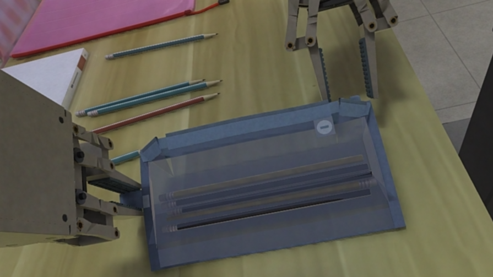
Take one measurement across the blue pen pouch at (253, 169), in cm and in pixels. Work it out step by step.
Actual size ≈ 12.0 cm
Edges: (244, 116), (269, 251)
Size in the image = sqrt((269 - 244)^2 + (251 - 116)^2) = 137 px
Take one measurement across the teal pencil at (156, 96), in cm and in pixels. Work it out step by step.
Actual size ≈ 19.0 cm
Edges: (87, 114), (223, 80)
Size in the image = sqrt((223 - 87)^2 + (114 - 80)^2) = 140 px
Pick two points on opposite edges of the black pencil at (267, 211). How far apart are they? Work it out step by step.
Actual size ≈ 15.4 cm
Edges: (173, 229), (344, 198)
Size in the image = sqrt((344 - 173)^2 + (229 - 198)^2) = 174 px
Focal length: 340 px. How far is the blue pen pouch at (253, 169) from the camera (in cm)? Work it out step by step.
Distance from the camera = focal length * actual size / size in the image = 340 * 12.0 / 137 = 29.8 cm
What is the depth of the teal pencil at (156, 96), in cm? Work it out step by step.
Distance from the camera = focal length * actual size / size in the image = 340 * 19.0 / 140 = 46.1 cm
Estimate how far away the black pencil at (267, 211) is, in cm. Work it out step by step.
Distance from the camera = focal length * actual size / size in the image = 340 * 15.4 / 174 = 30.1 cm
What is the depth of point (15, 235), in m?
0.168
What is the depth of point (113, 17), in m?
0.613
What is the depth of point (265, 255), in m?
0.297
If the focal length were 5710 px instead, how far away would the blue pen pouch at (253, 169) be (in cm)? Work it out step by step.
Distance from the camera = focal length * actual size / size in the image = 5710 * 12.0 / 137 = 500.1 cm
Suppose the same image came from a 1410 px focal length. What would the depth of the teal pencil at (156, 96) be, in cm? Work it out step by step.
Distance from the camera = focal length * actual size / size in the image = 1410 * 19.0 / 140 = 191.4 cm
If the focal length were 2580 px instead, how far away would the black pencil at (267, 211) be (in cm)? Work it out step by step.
Distance from the camera = focal length * actual size / size in the image = 2580 * 15.4 / 174 = 228.3 cm
